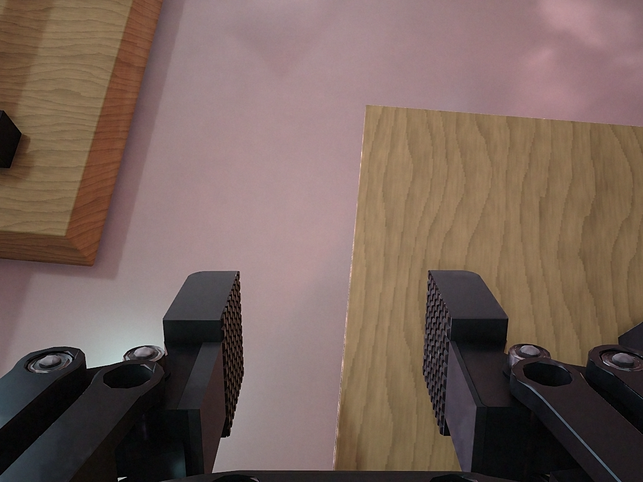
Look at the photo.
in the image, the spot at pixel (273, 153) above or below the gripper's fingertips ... above
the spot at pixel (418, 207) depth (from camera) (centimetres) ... 15.5
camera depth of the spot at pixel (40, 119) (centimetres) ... 27.8
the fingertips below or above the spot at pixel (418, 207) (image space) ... below
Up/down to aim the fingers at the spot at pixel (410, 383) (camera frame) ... down
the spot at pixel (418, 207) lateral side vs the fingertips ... right
